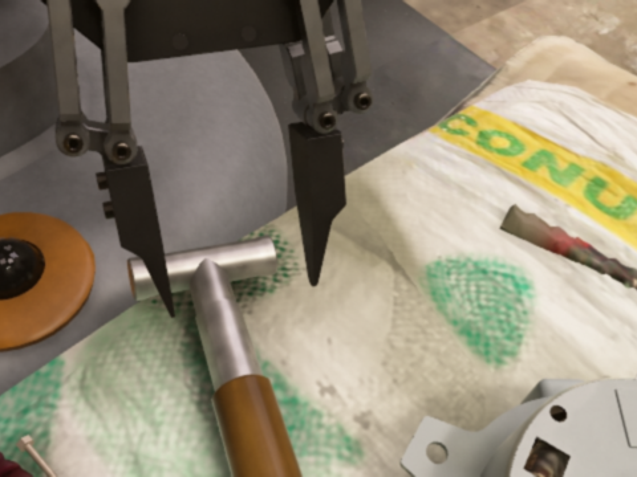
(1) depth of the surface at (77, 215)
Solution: Around 44.0 cm
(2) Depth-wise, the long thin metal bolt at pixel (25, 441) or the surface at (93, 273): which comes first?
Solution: The long thin metal bolt at pixel (25, 441)
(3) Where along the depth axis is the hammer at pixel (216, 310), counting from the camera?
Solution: Around 29.2 cm
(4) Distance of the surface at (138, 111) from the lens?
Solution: Around 49.8 cm
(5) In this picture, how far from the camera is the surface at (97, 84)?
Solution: Around 50.6 cm
